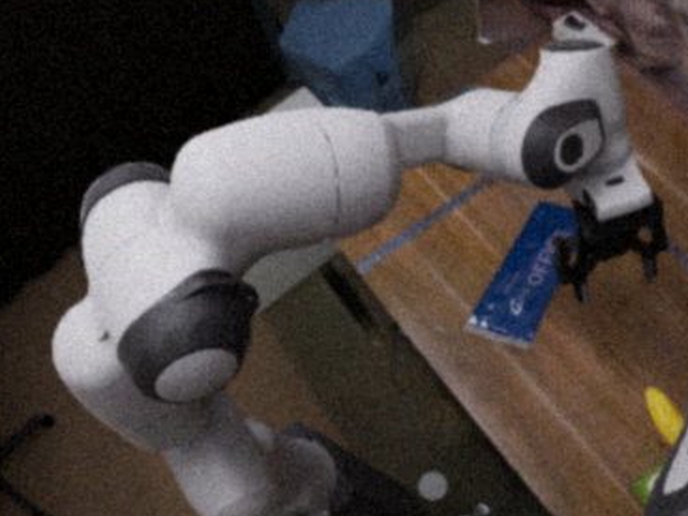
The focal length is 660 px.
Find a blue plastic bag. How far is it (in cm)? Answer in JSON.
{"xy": [529, 271], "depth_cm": 115.3}
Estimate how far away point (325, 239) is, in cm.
50.9
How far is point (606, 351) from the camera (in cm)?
106.2
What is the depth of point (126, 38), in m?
2.02
